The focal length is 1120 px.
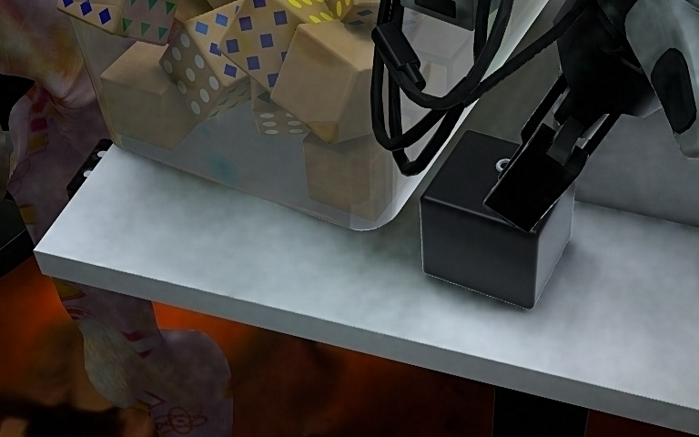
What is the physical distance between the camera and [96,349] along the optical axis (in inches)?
45.37

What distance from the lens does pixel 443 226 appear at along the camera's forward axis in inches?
26.86

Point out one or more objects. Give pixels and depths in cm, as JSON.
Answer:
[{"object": "tan block", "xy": [326, 130], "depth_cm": 68.6}]

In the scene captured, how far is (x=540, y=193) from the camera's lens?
1.740ft

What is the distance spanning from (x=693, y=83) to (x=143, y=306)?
0.77 m

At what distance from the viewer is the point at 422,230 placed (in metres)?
0.70

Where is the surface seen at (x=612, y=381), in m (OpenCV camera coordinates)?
(0.155, 0.096, 0.659)

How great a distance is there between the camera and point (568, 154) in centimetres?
51.4

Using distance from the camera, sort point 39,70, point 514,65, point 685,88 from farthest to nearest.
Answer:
point 39,70 > point 514,65 > point 685,88

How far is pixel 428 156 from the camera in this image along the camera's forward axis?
19.00 inches

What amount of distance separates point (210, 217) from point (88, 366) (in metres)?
0.45

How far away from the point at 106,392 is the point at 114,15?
551mm

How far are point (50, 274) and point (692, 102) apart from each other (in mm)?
491

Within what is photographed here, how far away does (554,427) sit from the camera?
2.784 feet

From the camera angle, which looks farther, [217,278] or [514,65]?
[217,278]

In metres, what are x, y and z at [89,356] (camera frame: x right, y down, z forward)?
(-0.269, 0.142, 1.157)

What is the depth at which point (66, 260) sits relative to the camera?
0.76 metres

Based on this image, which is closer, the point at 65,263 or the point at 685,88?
the point at 685,88
